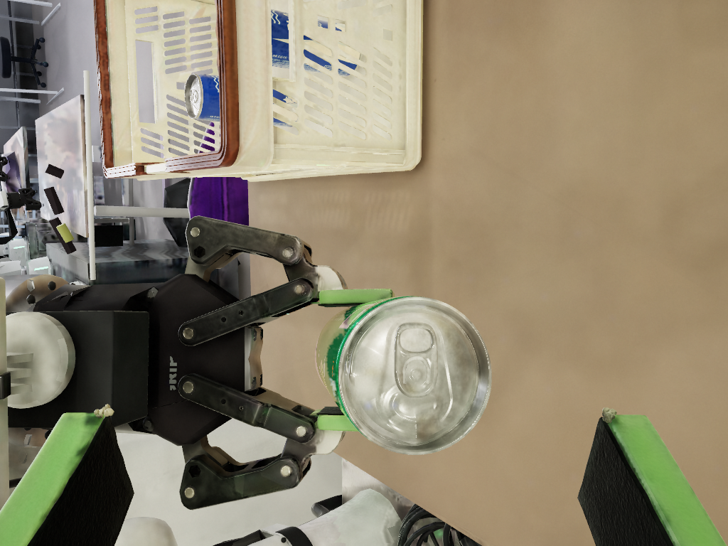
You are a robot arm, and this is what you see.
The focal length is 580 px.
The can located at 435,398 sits 190 millimetres from the camera.
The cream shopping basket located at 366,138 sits 543 millimetres from the camera.
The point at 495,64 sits 495 millimetres from the camera.
